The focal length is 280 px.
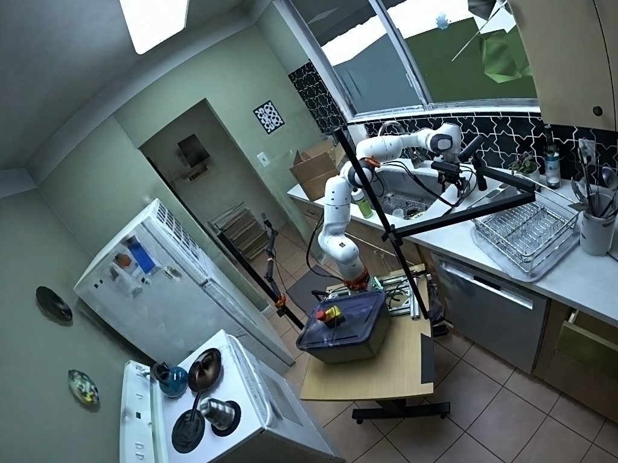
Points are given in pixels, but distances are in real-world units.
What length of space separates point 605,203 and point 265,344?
2.152 meters

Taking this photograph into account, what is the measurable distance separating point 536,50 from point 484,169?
42.7 cm

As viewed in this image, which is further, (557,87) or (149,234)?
(149,234)

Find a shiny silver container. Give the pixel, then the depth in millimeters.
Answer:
[211, 406], 960 millimeters

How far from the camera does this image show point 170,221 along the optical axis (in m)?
1.822

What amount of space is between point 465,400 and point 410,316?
0.779 metres

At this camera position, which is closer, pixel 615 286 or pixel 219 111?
pixel 615 286

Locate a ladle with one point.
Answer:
(607,171)

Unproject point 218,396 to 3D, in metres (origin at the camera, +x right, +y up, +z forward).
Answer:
(-0.436, -0.794, 1.146)

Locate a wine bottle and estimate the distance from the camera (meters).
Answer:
(550, 165), 0.882 meters

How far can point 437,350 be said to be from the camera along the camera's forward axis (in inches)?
64.00

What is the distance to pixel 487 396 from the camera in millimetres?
1196

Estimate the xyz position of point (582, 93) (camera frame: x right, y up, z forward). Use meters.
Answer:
(0.774, 0.391, 0.460)

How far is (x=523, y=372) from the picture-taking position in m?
1.156

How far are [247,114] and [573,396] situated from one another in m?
3.030

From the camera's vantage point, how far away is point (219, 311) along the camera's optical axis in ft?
5.742

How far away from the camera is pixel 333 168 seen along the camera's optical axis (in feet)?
6.537

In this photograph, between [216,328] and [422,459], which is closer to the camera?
[422,459]

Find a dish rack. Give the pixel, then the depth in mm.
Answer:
(477, 226), 1044 mm

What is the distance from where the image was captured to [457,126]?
1053 millimetres

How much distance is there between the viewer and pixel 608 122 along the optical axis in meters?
0.429
